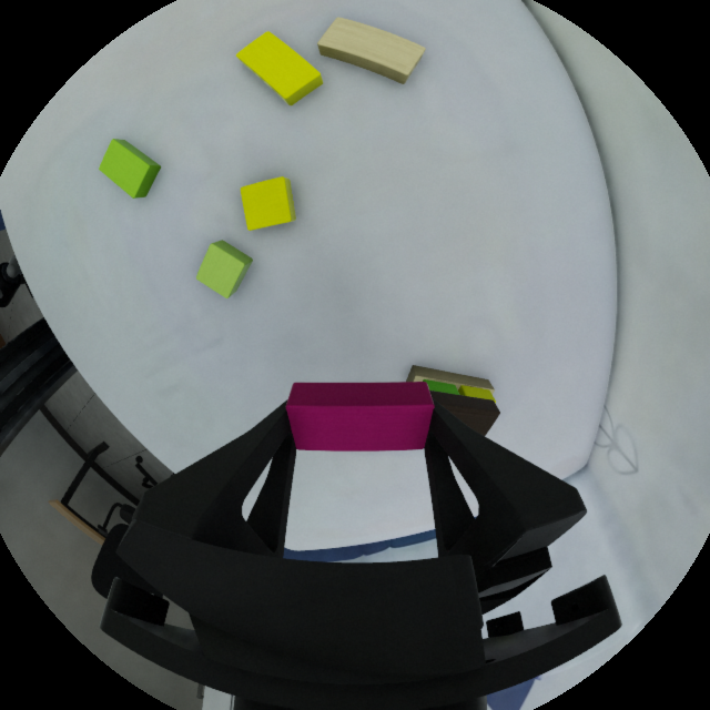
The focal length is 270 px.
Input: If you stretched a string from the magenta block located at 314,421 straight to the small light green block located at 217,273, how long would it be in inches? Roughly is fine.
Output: 5 in
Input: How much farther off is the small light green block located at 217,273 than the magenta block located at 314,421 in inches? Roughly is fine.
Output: 2 in
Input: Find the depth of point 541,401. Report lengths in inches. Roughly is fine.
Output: 9 in
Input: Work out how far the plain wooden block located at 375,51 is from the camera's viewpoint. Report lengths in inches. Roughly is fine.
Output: 3 in
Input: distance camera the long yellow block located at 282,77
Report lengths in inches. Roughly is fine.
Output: 4 in
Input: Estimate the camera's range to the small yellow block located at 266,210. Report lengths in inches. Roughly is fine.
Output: 5 in
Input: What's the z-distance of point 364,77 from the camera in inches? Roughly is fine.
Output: 4 in
